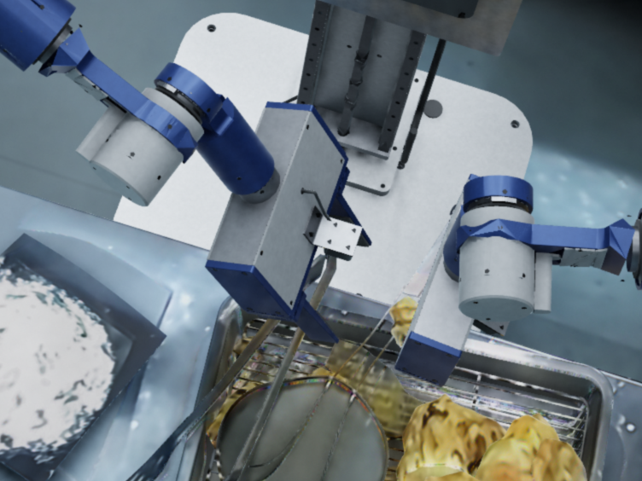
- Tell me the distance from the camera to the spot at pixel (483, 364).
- 1.78 m
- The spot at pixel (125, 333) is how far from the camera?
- 1.77 m
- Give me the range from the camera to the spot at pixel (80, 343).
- 1.75 m
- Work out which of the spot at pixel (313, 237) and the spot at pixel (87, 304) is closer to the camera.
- the spot at pixel (313, 237)
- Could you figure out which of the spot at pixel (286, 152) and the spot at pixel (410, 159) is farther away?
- the spot at pixel (410, 159)
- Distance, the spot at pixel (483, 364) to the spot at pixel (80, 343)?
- 0.40 m
